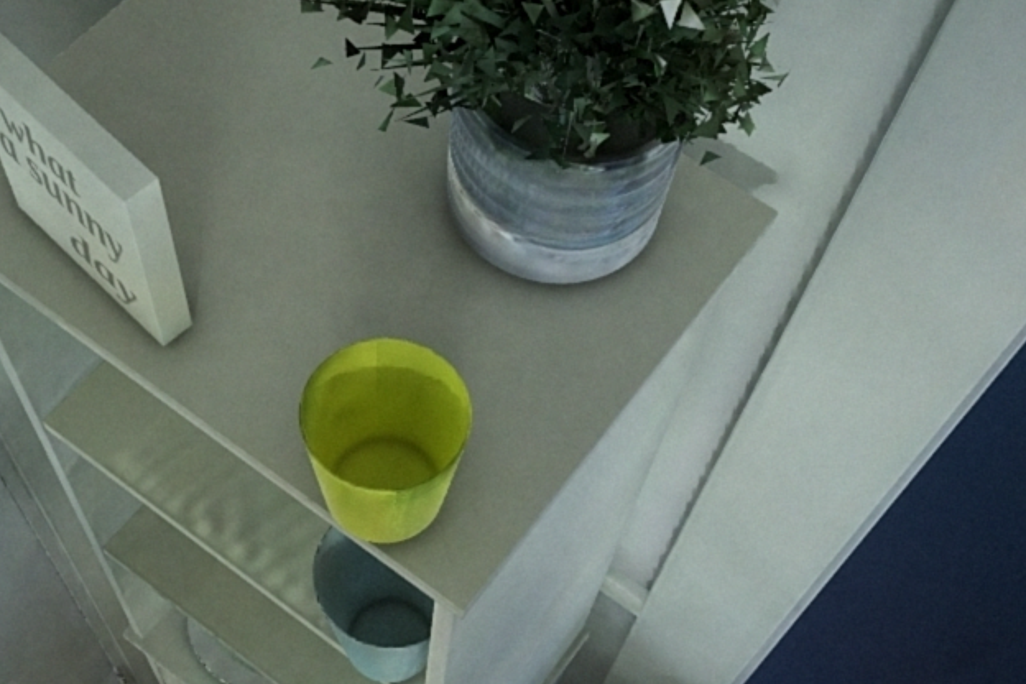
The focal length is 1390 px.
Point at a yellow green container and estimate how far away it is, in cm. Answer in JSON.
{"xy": [395, 403], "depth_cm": 68.1}
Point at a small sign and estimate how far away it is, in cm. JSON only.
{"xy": [109, 239], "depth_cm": 66.7}
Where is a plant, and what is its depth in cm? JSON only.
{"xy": [592, 160], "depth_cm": 66.1}
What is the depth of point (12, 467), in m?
1.388
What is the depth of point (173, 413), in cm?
100.5
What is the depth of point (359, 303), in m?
0.746
